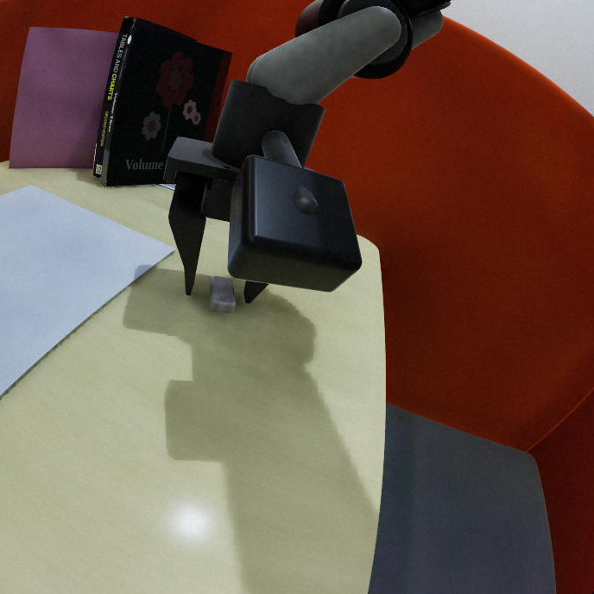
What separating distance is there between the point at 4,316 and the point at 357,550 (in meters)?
0.23

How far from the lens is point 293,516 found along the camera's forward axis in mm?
121

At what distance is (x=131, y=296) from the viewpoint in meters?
0.20

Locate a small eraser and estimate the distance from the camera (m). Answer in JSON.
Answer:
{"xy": [219, 297], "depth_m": 0.215}

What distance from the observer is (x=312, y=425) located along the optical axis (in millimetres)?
169

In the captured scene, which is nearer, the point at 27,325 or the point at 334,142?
the point at 27,325

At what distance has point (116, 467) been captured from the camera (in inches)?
4.23

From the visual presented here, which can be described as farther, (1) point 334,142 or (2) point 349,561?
(1) point 334,142

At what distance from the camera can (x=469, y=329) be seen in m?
0.52

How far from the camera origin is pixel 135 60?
0.24 meters

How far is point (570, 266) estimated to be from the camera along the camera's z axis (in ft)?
1.35

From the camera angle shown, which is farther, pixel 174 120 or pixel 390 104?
pixel 390 104

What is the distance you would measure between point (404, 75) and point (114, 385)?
48.1 centimetres

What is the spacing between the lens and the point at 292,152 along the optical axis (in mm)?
124

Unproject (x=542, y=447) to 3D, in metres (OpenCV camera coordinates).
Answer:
(0.665, 0.416, 0.595)

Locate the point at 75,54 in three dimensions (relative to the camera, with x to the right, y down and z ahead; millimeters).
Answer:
(-272, -299, 232)

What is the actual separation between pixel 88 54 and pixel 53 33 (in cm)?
6.1

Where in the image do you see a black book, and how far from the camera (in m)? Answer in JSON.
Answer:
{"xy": [171, 77], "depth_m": 0.282}

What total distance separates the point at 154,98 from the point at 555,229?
625mm
